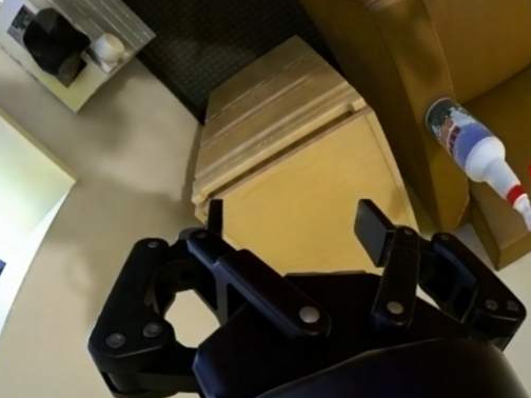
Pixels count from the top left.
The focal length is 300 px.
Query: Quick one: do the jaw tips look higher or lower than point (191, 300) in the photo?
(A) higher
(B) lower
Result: A
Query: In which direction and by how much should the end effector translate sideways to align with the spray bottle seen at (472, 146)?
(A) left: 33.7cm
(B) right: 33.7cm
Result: B
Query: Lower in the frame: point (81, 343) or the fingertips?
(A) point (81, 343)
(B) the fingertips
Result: A
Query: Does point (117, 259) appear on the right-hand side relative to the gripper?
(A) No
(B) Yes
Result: A
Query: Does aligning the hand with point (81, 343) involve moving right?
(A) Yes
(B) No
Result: B
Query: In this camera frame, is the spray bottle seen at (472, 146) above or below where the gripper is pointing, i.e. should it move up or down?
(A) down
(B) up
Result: B
